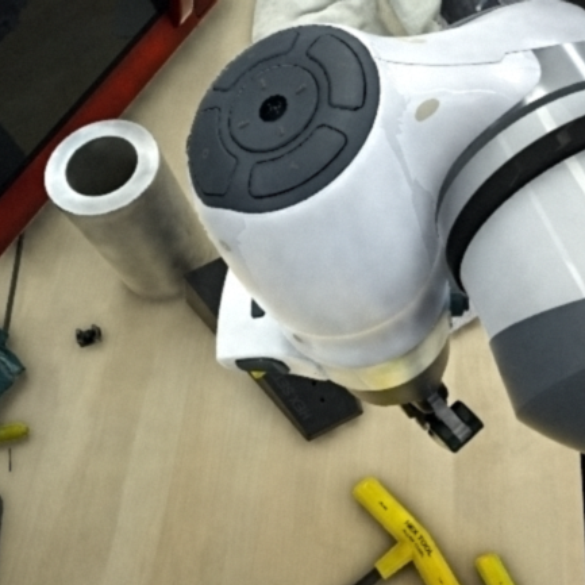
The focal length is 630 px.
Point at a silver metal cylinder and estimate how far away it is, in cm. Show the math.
Position in the image: (157, 237)
Edge pixels: (91, 244), (172, 172)
Apparent size = √((172 − 91)² + (244 − 172)²) = 108 px
Physical size ≈ 9.7 cm
Depth = focal length × physical size ÷ apparent size = 630 × 9.7 ÷ 108 = 56.6 cm
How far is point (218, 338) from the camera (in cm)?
35.0
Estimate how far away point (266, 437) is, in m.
0.586
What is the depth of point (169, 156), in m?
0.733
